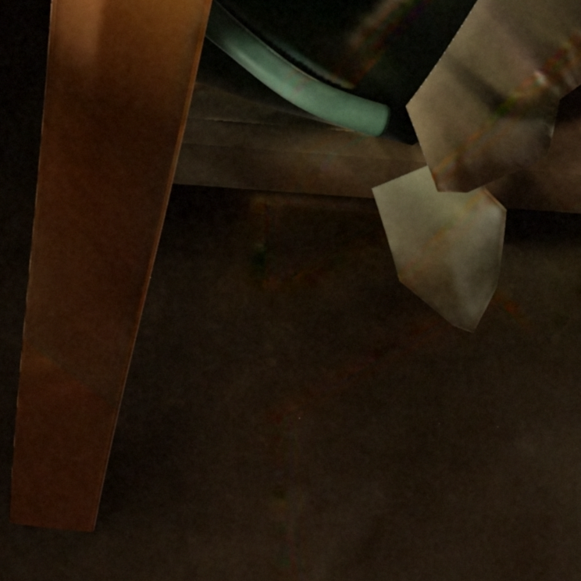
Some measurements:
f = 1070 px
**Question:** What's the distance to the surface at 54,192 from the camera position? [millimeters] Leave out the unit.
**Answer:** 430

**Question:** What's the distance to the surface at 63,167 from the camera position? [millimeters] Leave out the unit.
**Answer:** 419

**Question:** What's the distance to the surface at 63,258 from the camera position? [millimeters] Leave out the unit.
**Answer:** 460

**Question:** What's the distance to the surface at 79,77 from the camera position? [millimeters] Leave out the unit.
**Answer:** 385

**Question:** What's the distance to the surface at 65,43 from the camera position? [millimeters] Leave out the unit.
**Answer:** 374

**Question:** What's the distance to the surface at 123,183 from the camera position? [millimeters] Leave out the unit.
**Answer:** 425

